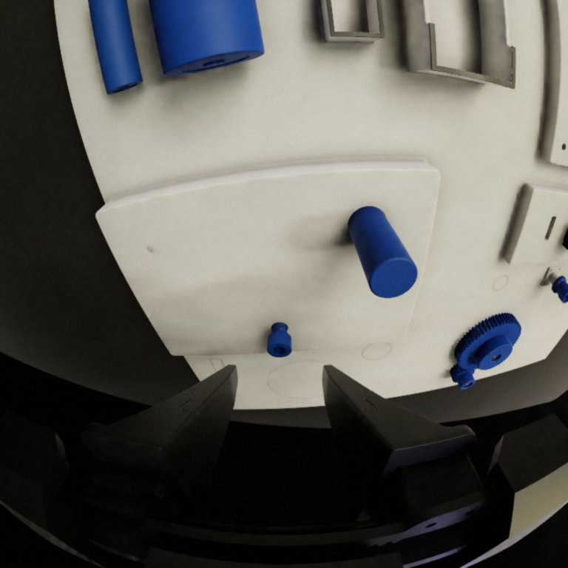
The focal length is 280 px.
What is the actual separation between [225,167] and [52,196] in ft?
0.35

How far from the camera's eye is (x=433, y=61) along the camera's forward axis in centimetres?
6.0

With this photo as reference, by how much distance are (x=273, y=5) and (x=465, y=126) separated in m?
0.09

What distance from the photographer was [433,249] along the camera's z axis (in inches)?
5.20

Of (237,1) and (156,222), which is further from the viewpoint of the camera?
(156,222)

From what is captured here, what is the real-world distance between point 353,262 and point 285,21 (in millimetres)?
105

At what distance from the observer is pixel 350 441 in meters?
0.09

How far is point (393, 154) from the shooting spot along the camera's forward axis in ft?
0.33

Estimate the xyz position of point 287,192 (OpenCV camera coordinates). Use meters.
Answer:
(0.001, -0.034, 0.101)

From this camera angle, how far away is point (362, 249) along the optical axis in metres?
0.09

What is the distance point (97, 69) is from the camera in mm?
73

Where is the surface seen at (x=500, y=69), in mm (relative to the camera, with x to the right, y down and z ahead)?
(83, -82, 61)

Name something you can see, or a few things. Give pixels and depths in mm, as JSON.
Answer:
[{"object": "small blue bolt", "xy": [279, 336], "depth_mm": 138}, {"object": "large blue gear", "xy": [489, 344], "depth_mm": 167}, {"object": "small blue gear", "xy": [461, 376], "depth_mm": 198}, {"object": "thin blue cylinder", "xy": [122, 46], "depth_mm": 61}]

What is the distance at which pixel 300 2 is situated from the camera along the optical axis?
63 millimetres

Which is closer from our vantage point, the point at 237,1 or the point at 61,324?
the point at 237,1

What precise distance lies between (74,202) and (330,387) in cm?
16.1

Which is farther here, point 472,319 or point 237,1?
point 472,319

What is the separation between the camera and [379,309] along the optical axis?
141 mm
